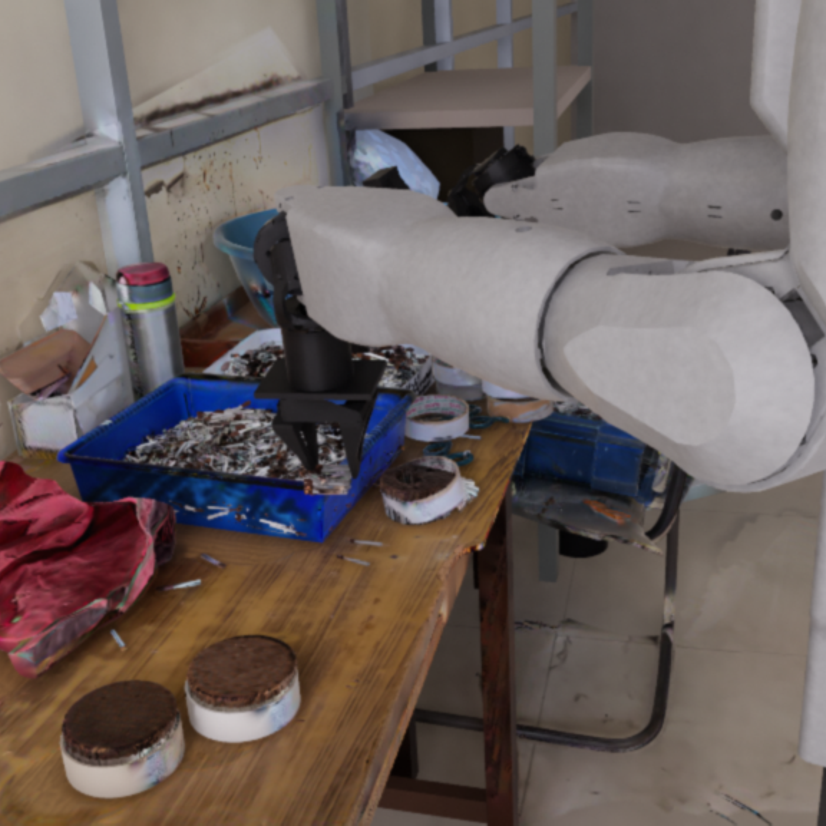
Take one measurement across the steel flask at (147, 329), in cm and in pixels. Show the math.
Actual span: about 6.5 cm
Opposite edges: (123, 334), (177, 325)
Span in pixels = sqrt((177 - 123)^2 + (334 - 325)^2) = 55 px
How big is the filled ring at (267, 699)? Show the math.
Actual span: about 8.4 cm
Opposite edges: (185, 693), (298, 683)
Span in pixels = sqrt((298 - 185)^2 + (693 - 683)^2) = 113 px
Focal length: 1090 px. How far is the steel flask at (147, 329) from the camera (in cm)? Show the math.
Depth = focal length * actual span / span in pixels = 1090 * 6.5 / 55 = 128.8 cm
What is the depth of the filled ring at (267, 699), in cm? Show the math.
Depth = focal length * actual span / span in pixels = 1090 * 8.4 / 113 = 81.0 cm
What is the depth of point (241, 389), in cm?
131.5
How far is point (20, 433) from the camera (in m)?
1.293
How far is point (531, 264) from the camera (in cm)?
62.8
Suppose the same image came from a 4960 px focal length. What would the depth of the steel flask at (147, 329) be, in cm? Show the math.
Depth = focal length * actual span / span in pixels = 4960 * 6.5 / 55 = 586.2 cm
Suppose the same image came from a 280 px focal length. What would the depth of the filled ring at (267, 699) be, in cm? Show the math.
Depth = focal length * actual span / span in pixels = 280 * 8.4 / 113 = 20.8 cm
